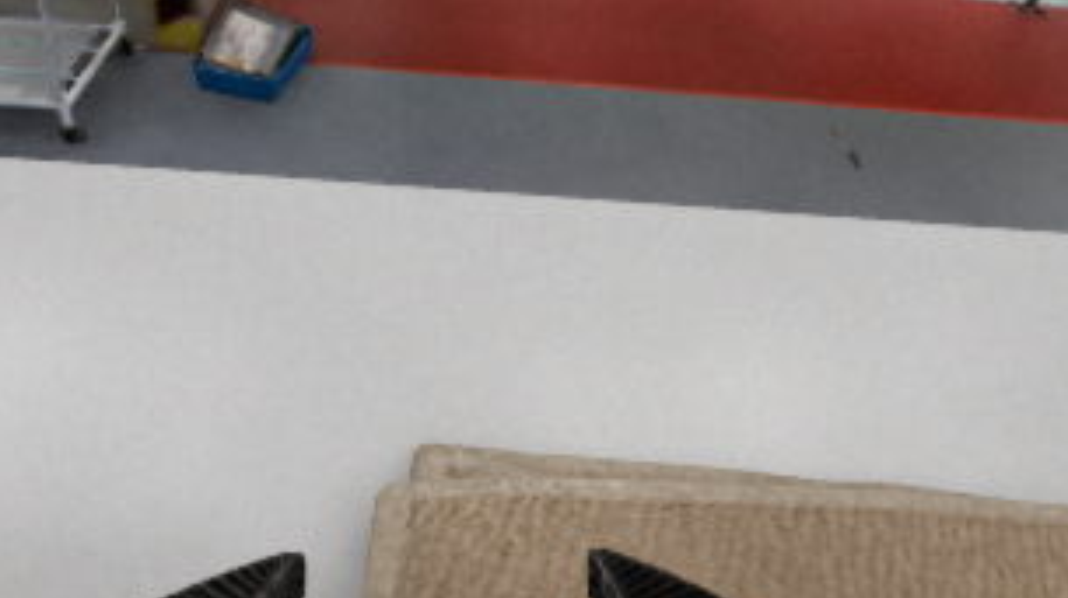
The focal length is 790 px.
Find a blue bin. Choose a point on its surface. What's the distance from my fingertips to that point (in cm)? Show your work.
Where the fingertips would meet: at (449, 547), depth ~ 19.7 cm
Blue bin: at (229, 57), depth ~ 192.2 cm
Ahead = object depth - fingertip depth = 192.2 - 19.7 = 172.5 cm
Right of the fingertips ~ -62.3 cm
Down from the fingertips ~ -47.6 cm
Distance = sqrt(ahead**2 + right**2 + down**2) = sqrt(172.5**2 + (-62.3)**2 + (-47.6)**2) = 189.5 cm
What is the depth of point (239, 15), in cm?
195.0
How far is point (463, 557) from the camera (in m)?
0.285
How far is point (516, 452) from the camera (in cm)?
35.7
